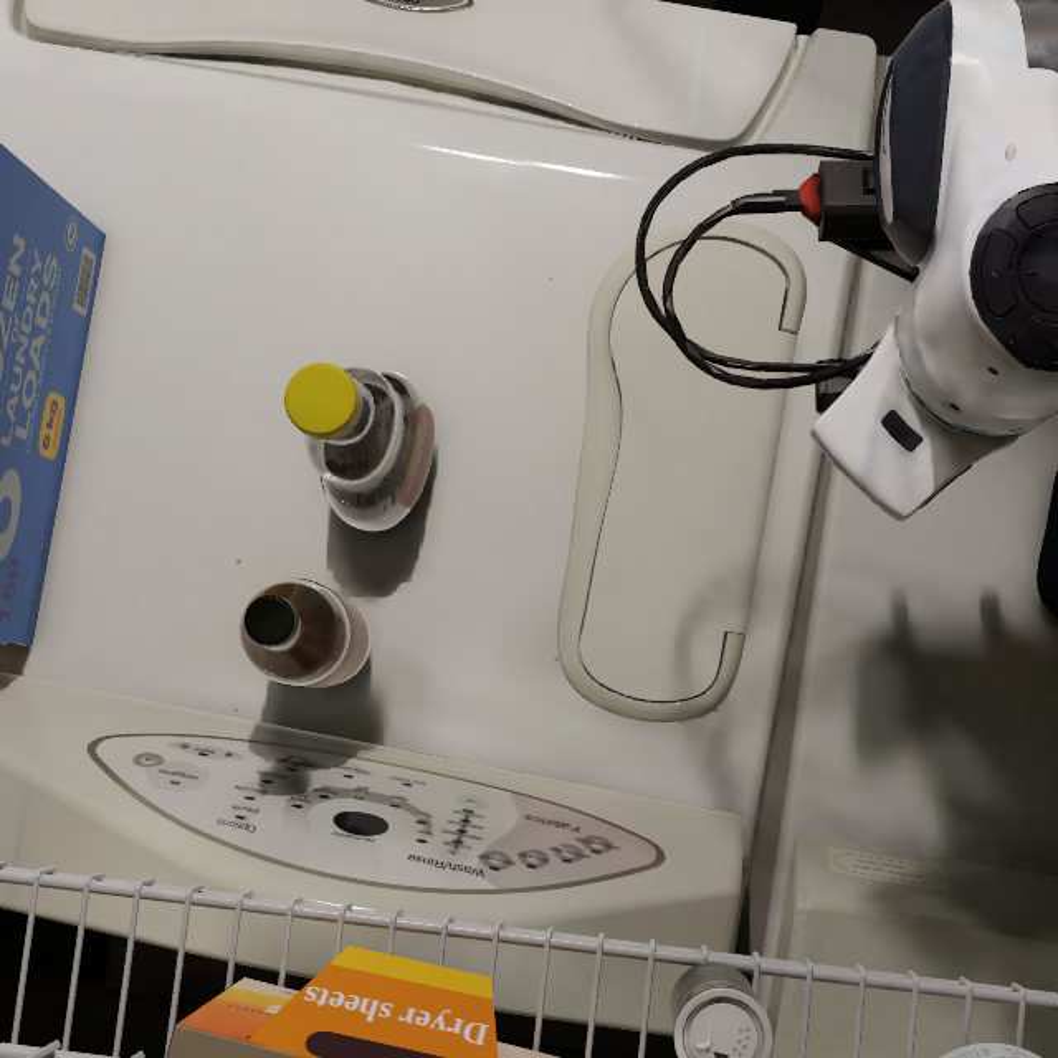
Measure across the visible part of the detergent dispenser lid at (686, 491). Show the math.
Real size ≈ 10.2 cm
Opposite edges: (611, 484), (768, 499)
Size in pixels = √((768 - 611)² + (499 - 484)²) = 158 px
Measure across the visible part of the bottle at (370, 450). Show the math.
Real size ≈ 9.4 cm
Opposite edges: (336, 512), (410, 380)
Size in pixels = √((410 - 336)² + (512 - 380)²) = 151 px
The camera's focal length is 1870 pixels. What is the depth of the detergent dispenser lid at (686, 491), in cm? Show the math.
Distance from the camera = focal length × real size / size in pixels = 1870 × 10.2 / 158 = 120.7 cm
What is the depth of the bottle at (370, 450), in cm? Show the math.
Distance from the camera = focal length × real size / size in pixels = 1870 × 9.4 / 151 = 116.4 cm
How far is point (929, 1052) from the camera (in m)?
1.118
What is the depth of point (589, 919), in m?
1.082
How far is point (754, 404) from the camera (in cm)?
121.7
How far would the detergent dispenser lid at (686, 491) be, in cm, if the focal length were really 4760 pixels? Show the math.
Distance from the camera = focal length × real size / size in pixels = 4760 × 10.2 / 158 = 307.3 cm
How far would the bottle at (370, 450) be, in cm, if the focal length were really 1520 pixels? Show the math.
Distance from the camera = focal length × real size / size in pixels = 1520 × 9.4 / 151 = 94.6 cm
